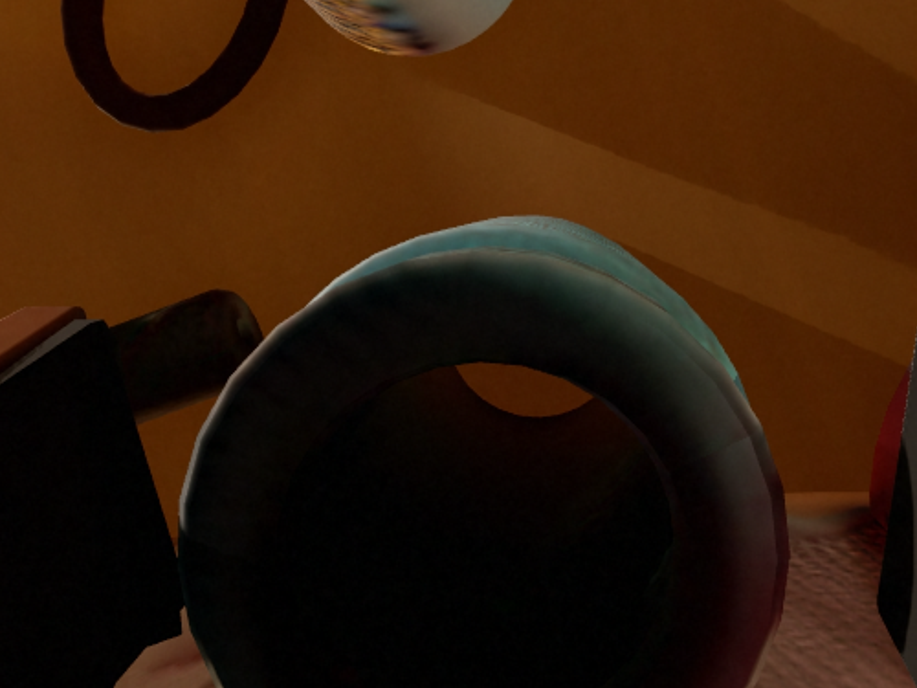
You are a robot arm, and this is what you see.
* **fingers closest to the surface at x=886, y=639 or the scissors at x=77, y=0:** the surface at x=886, y=639
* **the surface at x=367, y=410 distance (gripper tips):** 35 millimeters
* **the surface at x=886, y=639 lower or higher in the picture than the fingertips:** lower
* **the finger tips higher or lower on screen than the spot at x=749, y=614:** higher
